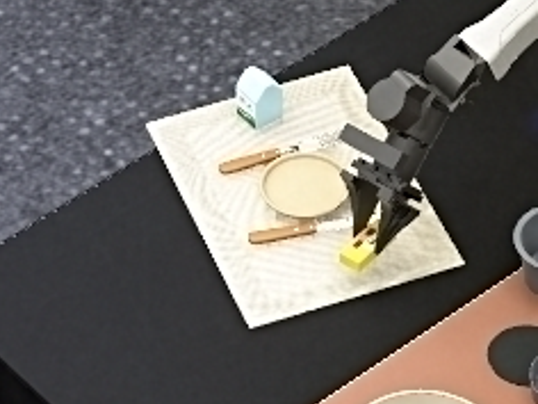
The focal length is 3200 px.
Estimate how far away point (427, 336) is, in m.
4.16
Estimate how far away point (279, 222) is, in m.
4.34
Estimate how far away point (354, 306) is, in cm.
422.6
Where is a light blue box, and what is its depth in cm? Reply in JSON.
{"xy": [265, 97], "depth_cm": 443.4}
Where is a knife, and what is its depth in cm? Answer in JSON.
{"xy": [306, 229], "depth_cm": 431.4}
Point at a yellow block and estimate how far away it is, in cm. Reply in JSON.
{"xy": [356, 256], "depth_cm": 420.4}
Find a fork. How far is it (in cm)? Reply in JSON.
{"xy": [226, 167], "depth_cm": 440.9}
